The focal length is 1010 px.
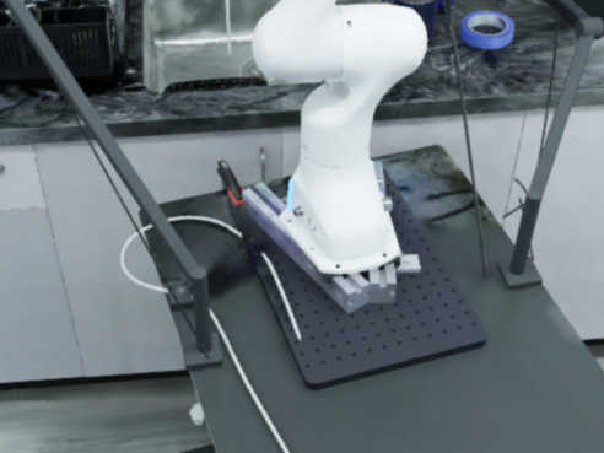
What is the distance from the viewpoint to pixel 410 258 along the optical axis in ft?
5.571

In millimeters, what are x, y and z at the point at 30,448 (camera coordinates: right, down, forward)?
(-658, 538, 2391)

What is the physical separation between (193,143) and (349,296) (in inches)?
21.03

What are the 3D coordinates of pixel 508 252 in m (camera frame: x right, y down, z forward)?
(0.355, 0.045, 1.759)

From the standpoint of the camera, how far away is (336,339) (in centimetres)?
158.4

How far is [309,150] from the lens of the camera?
5.247 ft

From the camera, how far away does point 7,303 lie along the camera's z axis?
220.1 centimetres

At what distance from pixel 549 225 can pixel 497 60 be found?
0.399 metres

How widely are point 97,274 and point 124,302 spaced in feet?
0.350

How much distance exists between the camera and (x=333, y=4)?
56.54 inches

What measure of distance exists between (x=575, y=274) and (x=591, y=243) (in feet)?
0.318

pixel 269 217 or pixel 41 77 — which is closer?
pixel 269 217

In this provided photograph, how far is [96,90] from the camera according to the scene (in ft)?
6.456

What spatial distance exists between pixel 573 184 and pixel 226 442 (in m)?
1.045

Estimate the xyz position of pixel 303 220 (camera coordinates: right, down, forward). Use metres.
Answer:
(0.002, -0.010, 1.681)

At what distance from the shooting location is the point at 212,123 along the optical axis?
1.919 metres

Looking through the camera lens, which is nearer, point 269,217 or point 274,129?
point 269,217

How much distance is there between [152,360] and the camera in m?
2.381

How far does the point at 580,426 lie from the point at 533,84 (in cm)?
75.3

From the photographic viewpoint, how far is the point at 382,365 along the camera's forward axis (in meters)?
1.548
